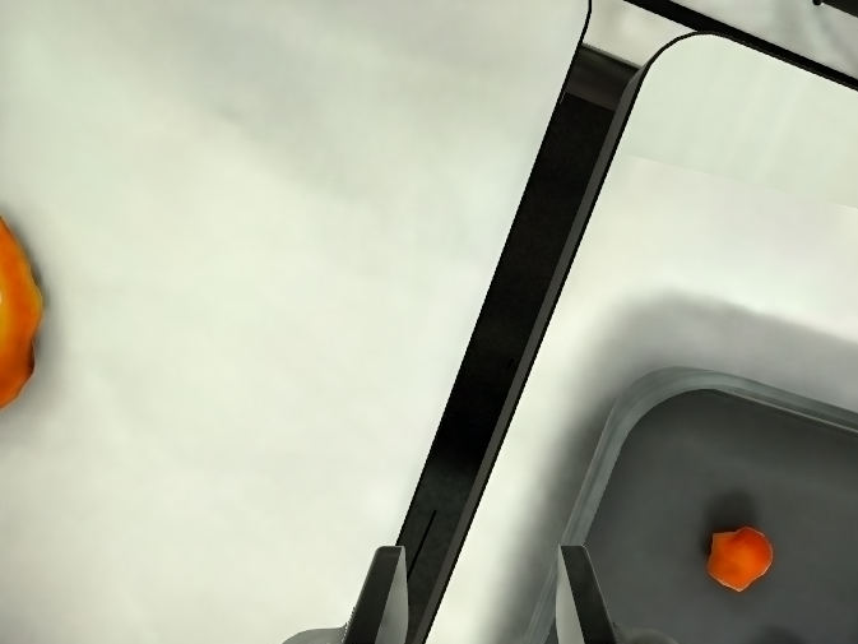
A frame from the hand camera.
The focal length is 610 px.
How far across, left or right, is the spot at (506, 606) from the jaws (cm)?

Right by 0.8 cm

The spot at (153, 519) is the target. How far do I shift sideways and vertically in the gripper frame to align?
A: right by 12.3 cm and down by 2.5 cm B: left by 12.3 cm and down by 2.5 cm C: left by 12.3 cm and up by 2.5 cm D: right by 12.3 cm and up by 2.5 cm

B

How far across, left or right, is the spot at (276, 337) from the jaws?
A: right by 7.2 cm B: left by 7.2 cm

B

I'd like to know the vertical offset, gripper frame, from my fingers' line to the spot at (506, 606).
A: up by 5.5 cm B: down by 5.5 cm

B

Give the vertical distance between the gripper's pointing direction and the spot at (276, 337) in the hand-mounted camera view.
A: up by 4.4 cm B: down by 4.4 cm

A

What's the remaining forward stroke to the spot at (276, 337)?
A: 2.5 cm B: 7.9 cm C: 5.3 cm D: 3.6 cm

B

